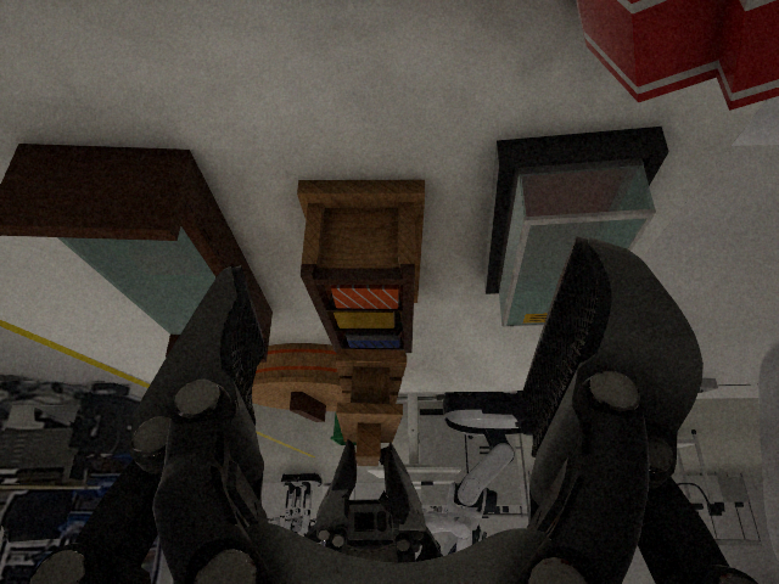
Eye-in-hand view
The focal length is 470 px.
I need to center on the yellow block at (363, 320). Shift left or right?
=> Left.
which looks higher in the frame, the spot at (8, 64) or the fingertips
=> The spot at (8, 64).
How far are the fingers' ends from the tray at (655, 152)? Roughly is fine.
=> 16 cm.
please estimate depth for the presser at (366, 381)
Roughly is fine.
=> 27 cm.
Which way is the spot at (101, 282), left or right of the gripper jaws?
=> Left.
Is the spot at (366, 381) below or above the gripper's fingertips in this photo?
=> Below.
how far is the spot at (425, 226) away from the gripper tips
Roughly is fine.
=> 18 cm.
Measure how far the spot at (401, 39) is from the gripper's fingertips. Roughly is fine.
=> 11 cm.
